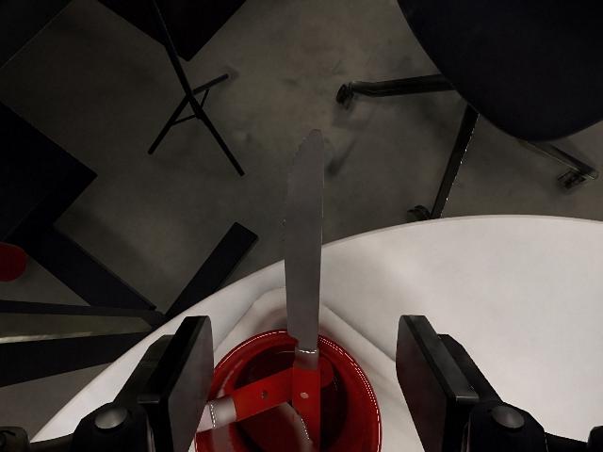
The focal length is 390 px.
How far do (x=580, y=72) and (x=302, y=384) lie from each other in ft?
2.219

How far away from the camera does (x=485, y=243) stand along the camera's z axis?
298 millimetres

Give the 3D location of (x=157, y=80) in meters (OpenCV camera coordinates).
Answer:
(-0.427, -0.433, 1.160)

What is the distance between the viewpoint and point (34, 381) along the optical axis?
37.54 inches

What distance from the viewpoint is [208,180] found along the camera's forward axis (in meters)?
1.082

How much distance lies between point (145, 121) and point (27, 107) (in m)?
0.350

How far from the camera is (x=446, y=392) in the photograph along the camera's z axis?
78 mm

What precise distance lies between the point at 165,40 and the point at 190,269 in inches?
21.58

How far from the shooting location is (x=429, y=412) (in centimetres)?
8.7

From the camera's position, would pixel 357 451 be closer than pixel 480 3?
Yes

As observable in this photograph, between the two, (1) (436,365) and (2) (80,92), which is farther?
(2) (80,92)

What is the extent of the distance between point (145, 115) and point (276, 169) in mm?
419

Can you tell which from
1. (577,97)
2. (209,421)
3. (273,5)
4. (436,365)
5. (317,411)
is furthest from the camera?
(273,5)

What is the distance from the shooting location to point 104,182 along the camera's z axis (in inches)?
42.55

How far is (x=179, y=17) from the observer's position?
1.028 m

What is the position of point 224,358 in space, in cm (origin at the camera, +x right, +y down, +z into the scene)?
(-3.8, 6.6, 19.5)

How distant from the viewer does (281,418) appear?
23.8cm
